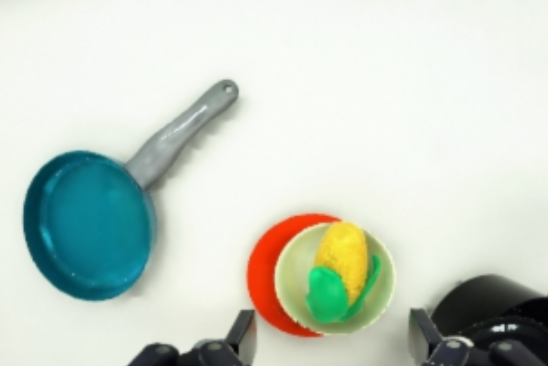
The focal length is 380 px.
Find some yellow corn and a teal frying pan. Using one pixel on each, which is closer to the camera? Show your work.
Yellow corn: pixel (349, 278), depth ≈ 23.0 cm
Teal frying pan: pixel (73, 216), depth ≈ 25.6 cm
Depths: 23.0 < 25.6
Closer: yellow corn
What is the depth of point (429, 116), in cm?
29.2
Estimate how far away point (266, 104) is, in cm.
27.6
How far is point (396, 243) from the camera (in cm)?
29.1
